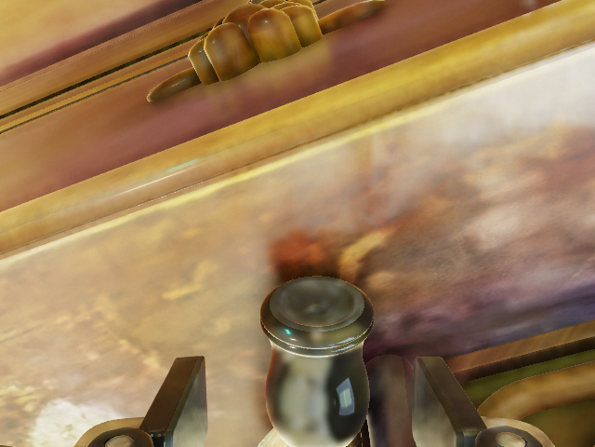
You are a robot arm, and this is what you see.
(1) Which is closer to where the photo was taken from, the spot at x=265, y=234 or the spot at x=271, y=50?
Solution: the spot at x=265, y=234
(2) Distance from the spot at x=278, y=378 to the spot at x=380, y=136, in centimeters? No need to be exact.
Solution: 8 cm
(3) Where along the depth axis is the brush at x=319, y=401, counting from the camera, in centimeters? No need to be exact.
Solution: 18 cm
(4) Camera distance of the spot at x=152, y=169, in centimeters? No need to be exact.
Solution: 18 cm
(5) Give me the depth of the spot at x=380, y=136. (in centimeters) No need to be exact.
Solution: 17 cm
